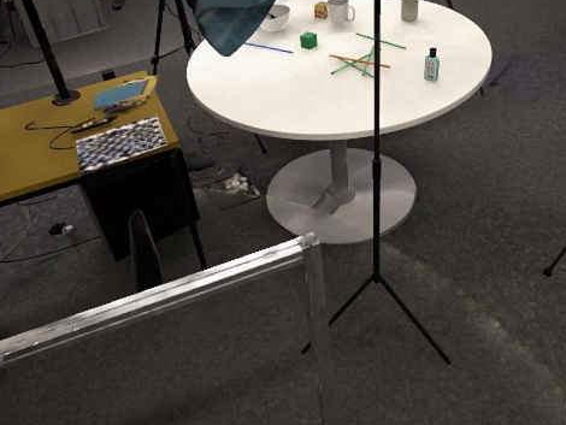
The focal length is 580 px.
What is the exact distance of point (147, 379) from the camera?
211.2 cm

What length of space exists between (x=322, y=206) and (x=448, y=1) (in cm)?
129.5

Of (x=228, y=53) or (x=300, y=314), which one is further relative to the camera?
(x=300, y=314)

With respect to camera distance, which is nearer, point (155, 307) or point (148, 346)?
point (155, 307)

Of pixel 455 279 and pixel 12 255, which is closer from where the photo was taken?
pixel 455 279

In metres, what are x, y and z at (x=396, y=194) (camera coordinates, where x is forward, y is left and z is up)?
(2.740, -0.537, 0.085)

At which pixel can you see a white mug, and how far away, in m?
(335,12), 2.450 m

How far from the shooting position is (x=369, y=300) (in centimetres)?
228.9

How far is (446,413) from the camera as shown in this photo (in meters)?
1.898

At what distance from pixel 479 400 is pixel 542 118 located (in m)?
1.776

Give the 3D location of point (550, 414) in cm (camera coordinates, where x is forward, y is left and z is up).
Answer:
(186.0, -85.9, -64.8)

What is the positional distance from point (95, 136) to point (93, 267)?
0.789m

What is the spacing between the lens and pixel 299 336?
2.191 meters

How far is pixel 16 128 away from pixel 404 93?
1411 mm

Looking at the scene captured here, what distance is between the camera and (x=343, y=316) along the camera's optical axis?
224.3cm

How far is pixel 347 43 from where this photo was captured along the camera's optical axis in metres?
2.368

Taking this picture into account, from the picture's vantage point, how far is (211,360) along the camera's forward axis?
2.148 metres

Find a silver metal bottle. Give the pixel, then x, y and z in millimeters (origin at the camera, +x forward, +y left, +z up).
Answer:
(406, 12), at (2432, -516, 836)

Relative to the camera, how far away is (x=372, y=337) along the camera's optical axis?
2.153 meters
